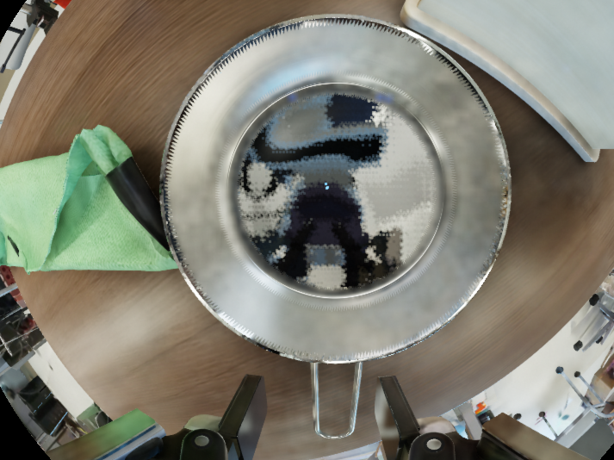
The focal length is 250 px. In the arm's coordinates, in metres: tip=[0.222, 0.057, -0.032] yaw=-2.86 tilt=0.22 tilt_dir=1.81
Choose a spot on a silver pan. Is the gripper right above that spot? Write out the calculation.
Silver pan: pixel (349, 178)
Spot straight below the gripper: (322, 348)
Gap right in the image ≈ 0.011 m
Gap up in the image ≈ 0.086 m
Image right, in the arm's axes = (cos(yaw), sin(yaw)) = (cos(-2.86), sin(-2.86)) = (-0.961, -0.278)
Image up, in the arm's axes = (-sin(yaw), cos(yaw)) = (0.278, -0.961)
Move = gap right * image right + gap up * image up = 0.011 * (-0.961, -0.278) + 0.086 * (0.278, -0.961) = (0.013, -0.086) m
New position = tip + move = (0.222, 0.057) + (0.013, -0.086) = (0.235, -0.029) m
Distance to move = sqrt(0.013^2 + (-0.086)^2) = 0.087 m
Lined up (within 0.02 m)? 0.087 >= 0.02, so no
